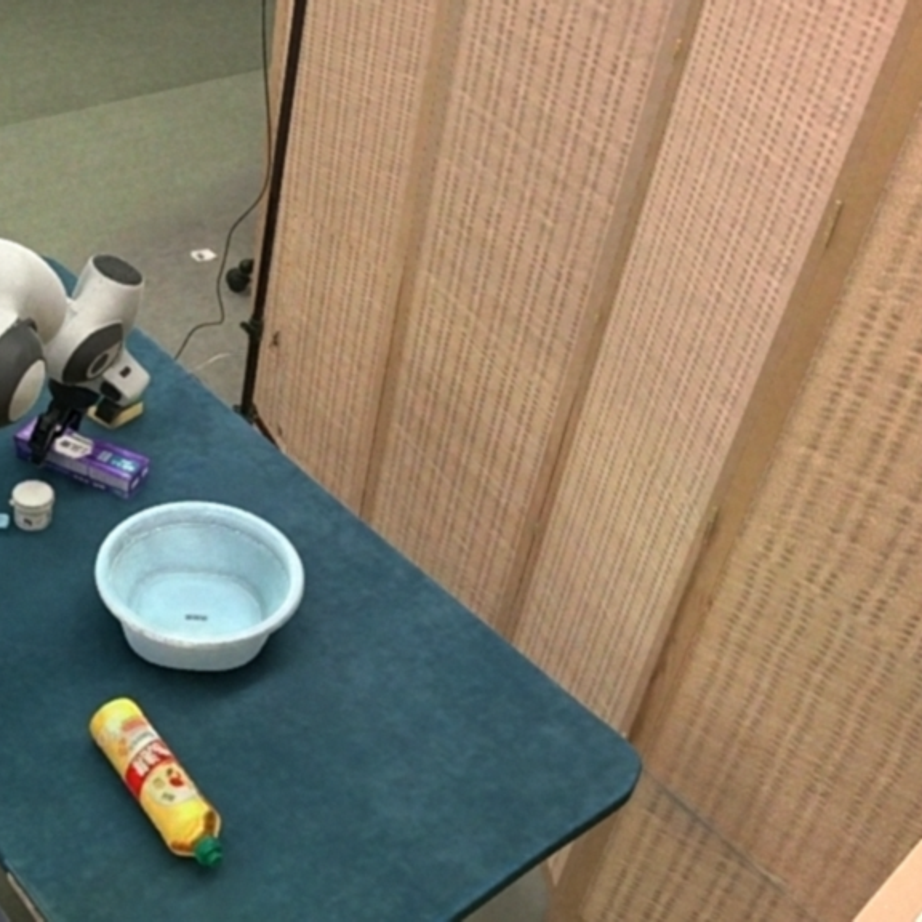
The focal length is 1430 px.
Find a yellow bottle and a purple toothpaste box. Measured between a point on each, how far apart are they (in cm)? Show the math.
Yellow bottle: at (132, 753), depth ≈ 158.9 cm
Purple toothpaste box: at (84, 452), depth ≈ 201.4 cm
Gap in the image plane ≈ 35.8 cm
Depth gap = 201.4 - 158.9 = 42.5 cm
Straight-line distance = √(gap in the image plane² + depth gap²) = √(35.8² + 42.5²) = 55.6 cm
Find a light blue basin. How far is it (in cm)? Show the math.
Pixel: (202, 570)
Edges: (97, 585), (304, 585)
Apparent size = 304 - 97 = 207 px
Physical size ≈ 25.4 cm
Depth = focal length × physical size / apparent size = 1430 × 25.4 / 207 = 175.5 cm
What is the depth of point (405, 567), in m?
1.968
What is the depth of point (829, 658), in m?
1.860
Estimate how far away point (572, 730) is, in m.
1.770
